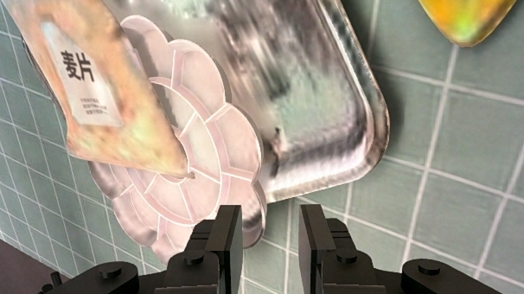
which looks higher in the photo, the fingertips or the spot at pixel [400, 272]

The fingertips.

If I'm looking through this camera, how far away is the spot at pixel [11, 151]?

487 mm.

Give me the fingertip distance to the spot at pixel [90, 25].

205 mm.

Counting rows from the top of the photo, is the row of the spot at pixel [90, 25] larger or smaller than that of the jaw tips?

Smaller.

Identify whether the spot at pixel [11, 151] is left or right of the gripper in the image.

Left.

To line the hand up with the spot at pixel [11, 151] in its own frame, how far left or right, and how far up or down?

Left 259 mm, then down 55 mm.

